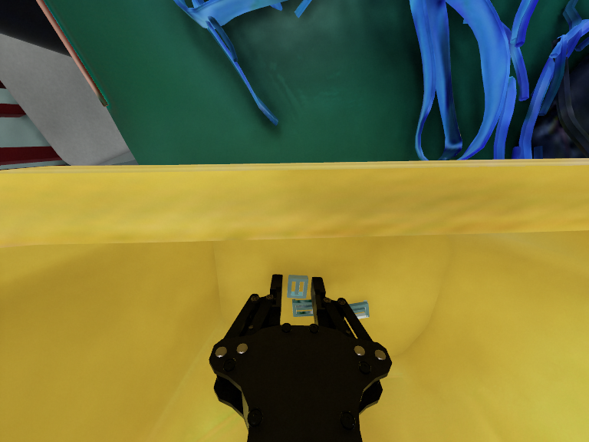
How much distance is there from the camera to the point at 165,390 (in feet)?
0.440

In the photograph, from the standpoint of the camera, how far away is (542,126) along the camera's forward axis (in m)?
0.135

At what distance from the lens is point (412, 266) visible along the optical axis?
17.0 cm

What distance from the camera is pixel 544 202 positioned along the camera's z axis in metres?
0.033

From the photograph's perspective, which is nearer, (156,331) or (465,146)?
(156,331)

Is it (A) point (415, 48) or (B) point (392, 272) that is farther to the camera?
(B) point (392, 272)

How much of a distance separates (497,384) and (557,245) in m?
0.110

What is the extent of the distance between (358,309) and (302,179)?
18.1cm

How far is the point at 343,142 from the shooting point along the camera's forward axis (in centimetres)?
14.6

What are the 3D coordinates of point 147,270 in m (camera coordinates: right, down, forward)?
(-0.080, 0.027, 0.115)

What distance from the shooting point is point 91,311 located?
9.2 centimetres

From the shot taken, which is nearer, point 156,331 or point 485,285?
point 156,331

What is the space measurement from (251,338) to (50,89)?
0.809 m

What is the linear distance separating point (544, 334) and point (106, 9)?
12.14 inches

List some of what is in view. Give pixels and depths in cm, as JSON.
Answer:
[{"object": "plastic clip", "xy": [298, 295], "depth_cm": 17.3}]

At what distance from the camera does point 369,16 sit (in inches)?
4.73

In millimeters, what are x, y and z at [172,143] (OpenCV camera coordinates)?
(-83, -53, 145)

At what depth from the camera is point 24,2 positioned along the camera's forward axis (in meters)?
0.310
